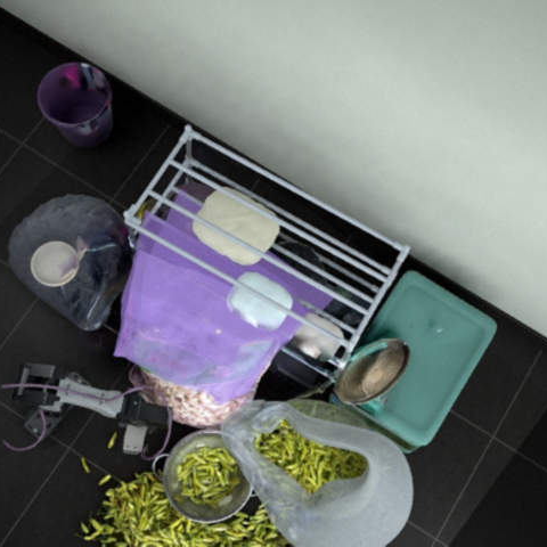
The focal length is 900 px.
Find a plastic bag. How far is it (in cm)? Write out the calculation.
Location: (356, 512)
Edges: (243, 472), (409, 472)
Size in the image = 409 - 243 = 166 px
Actual size ≈ 44.4 cm
Distance = focal length * actual size / size in the image = 900 * 44.4 / 166 = 240.7 cm
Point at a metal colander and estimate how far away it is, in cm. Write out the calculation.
Location: (177, 454)
Edges: (180, 440), (225, 519)
Size in the image = sqrt((225 - 180)^2 + (519 - 440)^2) = 91 px
Actual size ≈ 24.4 cm
Distance = focal length * actual size / size in the image = 900 * 24.4 / 91 = 241.3 cm
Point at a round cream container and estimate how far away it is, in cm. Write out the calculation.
Location: (54, 271)
Edges: (31, 263), (78, 263)
Size in the image = 78 - 31 = 47 px
Actual size ≈ 12.4 cm
Distance = focal length * actual size / size in the image = 900 * 12.4 / 47 = 237.4 cm
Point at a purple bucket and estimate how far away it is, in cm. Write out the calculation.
Location: (68, 108)
Edges: (51, 70), (109, 134)
Size in the image = sqrt((109 - 51)^2 + (134 - 70)^2) = 86 px
Actual size ≈ 25.2 cm
Distance = focal length * actual size / size in the image = 900 * 25.2 / 86 = 263.7 cm
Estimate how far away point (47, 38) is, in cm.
276.0
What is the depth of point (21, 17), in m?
2.761
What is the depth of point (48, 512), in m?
2.465
